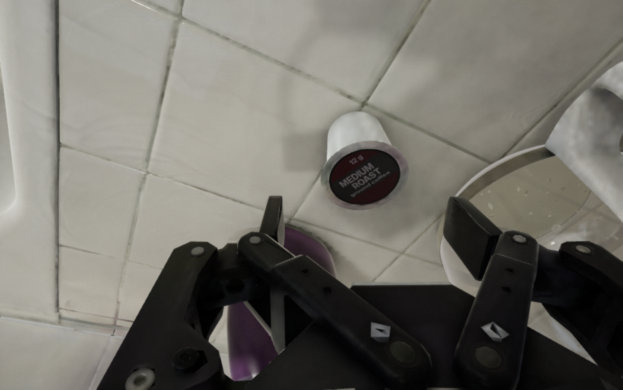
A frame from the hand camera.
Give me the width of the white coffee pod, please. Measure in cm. 4.6
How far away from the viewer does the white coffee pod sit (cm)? 17.9
